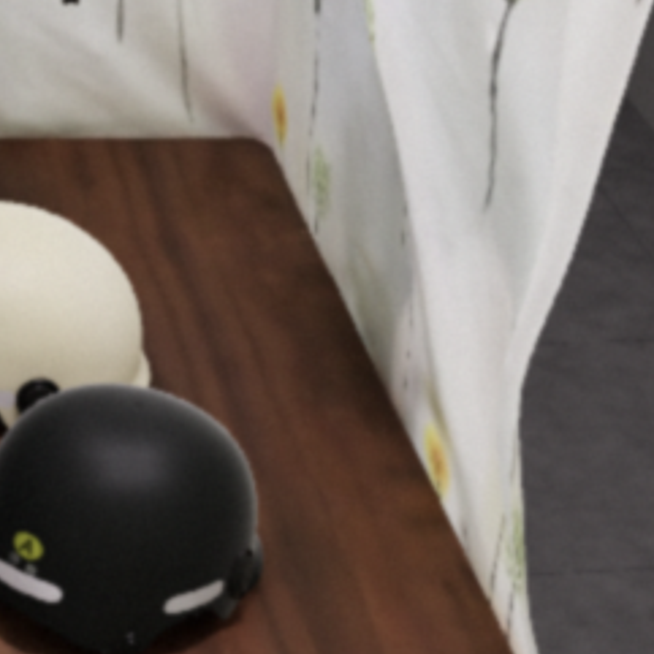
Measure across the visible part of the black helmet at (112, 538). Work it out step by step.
Physical size ≈ 21.6 cm
Edge pixels: (59, 634), (189, 402)
Size in pixels = √((189 − 59)² + (634 − 402)²) = 266 px
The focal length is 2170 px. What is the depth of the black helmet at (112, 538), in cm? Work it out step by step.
Distance = focal length × physical size / size in pixels = 2170 × 21.6 / 266 = 176.2 cm
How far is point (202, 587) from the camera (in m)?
1.68
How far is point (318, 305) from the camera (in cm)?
215.6
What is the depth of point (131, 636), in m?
1.66
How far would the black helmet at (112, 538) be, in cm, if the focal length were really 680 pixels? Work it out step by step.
Distance = focal length × physical size / size in pixels = 680 × 21.6 / 266 = 55.2 cm
